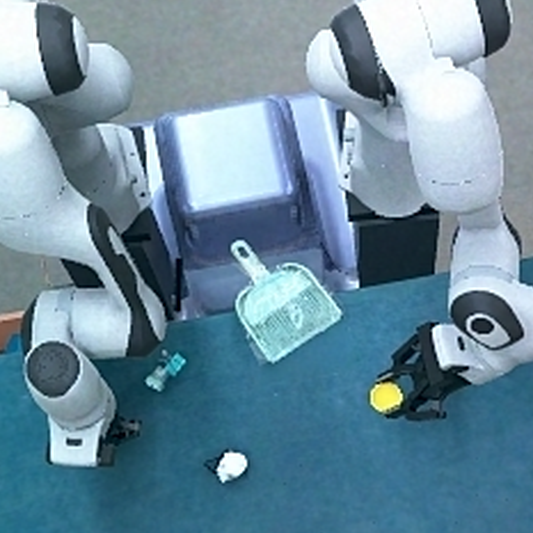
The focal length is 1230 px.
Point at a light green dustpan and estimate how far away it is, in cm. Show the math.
Location: (273, 300)
Opposite edges: (242, 240), (305, 340)
Span in the image = √((305 - 242)² + (340 - 240)²) = 118 px
Actual span ≈ 19.9 cm
Distance = focal length × actual span / span in the image = 1230 × 19.9 / 118 = 207.4 cm
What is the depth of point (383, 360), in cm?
201.5
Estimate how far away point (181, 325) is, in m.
2.016
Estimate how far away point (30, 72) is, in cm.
138.4
